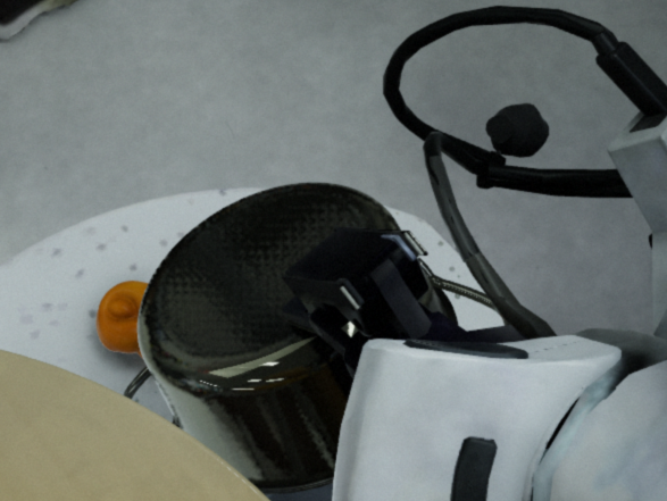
Given the surface at (66, 350) and the surface at (286, 417), return the one farther from the camera.
the surface at (66, 350)
Depth to the surface at (239, 201), please. A rough figure will do.
28 in
If I'm looking through this camera, how far away is the surface at (483, 330)? A rough figure will do.
21 in
please estimate depth for the surface at (186, 469)
A rough figure will do.
14 in
dist the surface at (206, 2) to the surface at (239, 201)? A rough figure will do.
35 in
